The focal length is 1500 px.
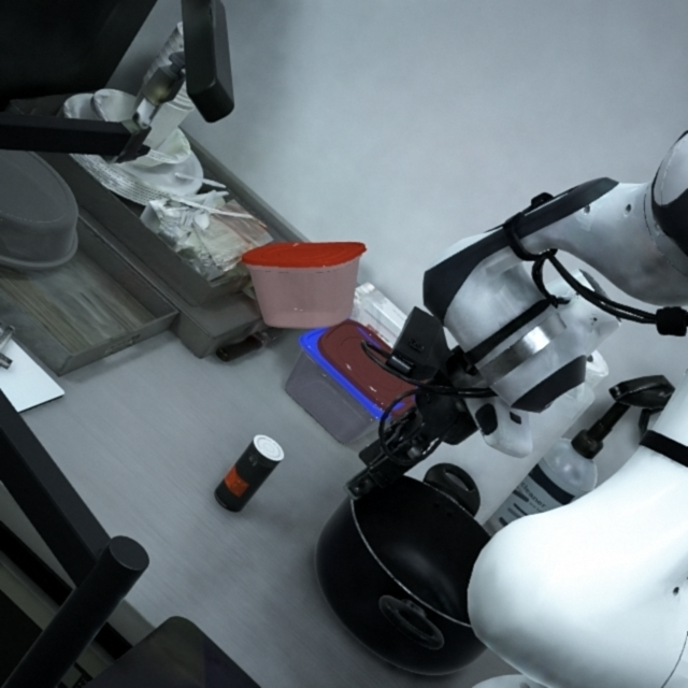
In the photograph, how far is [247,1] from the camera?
219.8cm

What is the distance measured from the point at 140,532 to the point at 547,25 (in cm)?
90.5

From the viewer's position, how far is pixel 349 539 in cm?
169.3

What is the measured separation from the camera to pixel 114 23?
2169mm

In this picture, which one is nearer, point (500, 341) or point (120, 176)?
point (500, 341)

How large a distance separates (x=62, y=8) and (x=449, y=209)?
0.602 meters

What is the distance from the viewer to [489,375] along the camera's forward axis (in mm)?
1451

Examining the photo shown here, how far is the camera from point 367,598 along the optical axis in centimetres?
167.1

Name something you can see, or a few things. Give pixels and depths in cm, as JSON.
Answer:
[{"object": "grey tray", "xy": [223, 323], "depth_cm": 201.4}, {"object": "red-lidded container", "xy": [296, 303], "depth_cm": 202.9}, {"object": "small black jar", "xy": [243, 489], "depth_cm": 173.9}]

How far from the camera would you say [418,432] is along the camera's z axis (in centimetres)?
157.8

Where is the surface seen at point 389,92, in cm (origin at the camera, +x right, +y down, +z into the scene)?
(6.5, -35.8, 214.5)

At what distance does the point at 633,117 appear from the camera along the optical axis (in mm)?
2020

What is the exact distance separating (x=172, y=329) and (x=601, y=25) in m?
0.701

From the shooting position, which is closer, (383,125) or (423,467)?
(423,467)

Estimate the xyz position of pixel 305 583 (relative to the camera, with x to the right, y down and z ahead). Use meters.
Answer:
(-0.044, 0.276, 1.738)

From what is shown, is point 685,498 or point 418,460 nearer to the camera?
point 685,498

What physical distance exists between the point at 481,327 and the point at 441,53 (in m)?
0.775

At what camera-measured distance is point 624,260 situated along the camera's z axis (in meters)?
1.268
